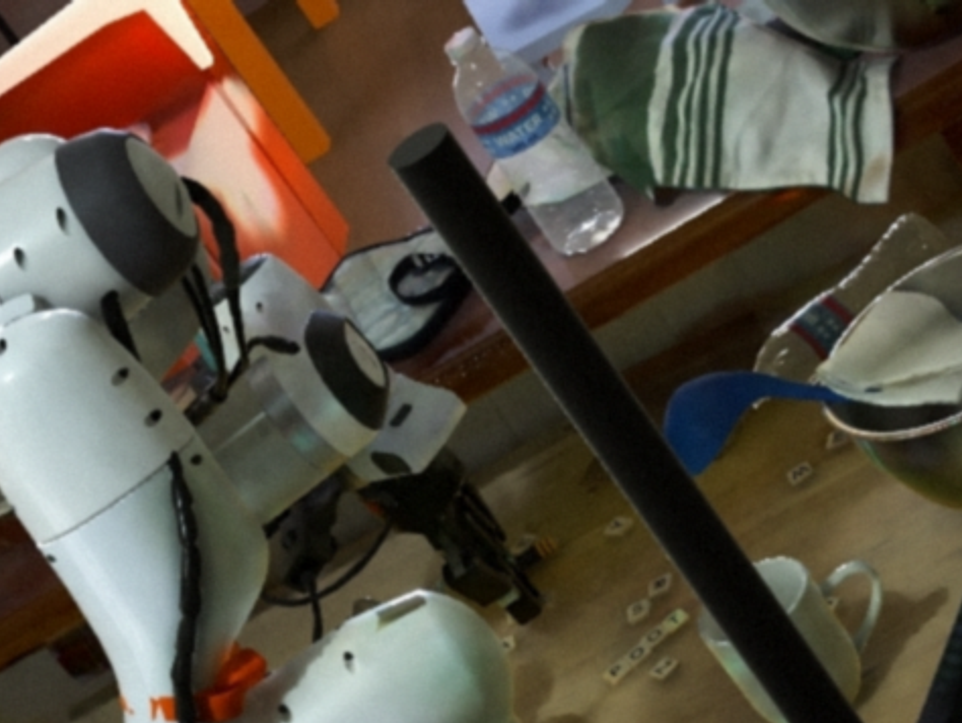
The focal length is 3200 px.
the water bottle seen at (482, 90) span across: 0.2 feet
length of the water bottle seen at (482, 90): 0.6 feet
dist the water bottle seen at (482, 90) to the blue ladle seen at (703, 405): 1.2 feet
